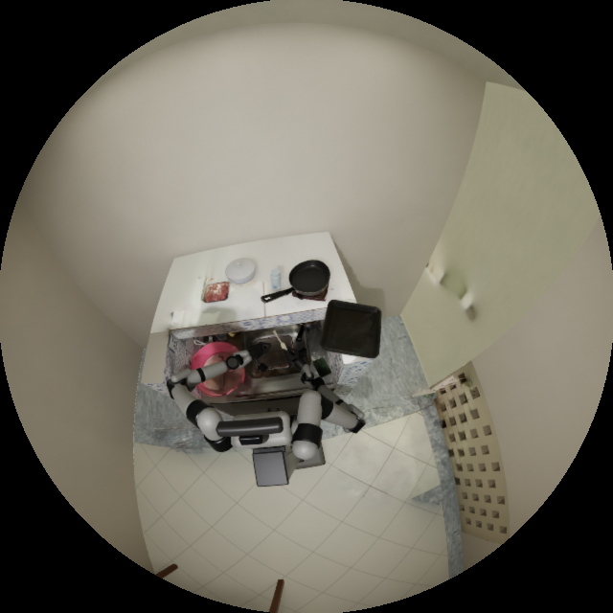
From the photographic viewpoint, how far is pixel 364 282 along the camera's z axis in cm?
177.2

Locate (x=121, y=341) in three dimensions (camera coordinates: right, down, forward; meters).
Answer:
(-2.045, 0.386, 1.694)

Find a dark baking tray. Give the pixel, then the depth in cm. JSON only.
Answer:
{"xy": [360, 335], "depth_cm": 86.5}

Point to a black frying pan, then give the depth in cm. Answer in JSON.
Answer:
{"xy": [306, 274], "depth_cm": 103.4}

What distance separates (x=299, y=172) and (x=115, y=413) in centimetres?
261.2

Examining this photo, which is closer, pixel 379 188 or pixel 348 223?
pixel 379 188

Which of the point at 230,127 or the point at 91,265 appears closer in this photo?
the point at 230,127

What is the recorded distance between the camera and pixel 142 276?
4.190 ft

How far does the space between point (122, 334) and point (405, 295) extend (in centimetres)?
313.3

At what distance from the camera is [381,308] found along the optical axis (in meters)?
2.174

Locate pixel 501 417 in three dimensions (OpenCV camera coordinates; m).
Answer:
(1.322, 0.750, 0.863)

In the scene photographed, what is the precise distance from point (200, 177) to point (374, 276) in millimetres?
1483

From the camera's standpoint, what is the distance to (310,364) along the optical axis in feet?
3.961

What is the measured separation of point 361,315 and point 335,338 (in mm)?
167

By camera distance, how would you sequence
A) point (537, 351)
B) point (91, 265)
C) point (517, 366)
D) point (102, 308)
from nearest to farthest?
point (537, 351) < point (517, 366) < point (91, 265) < point (102, 308)

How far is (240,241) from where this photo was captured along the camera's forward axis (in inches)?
49.57

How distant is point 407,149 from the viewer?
2.871 ft

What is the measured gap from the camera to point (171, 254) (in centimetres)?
120.6

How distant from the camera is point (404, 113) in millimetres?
694
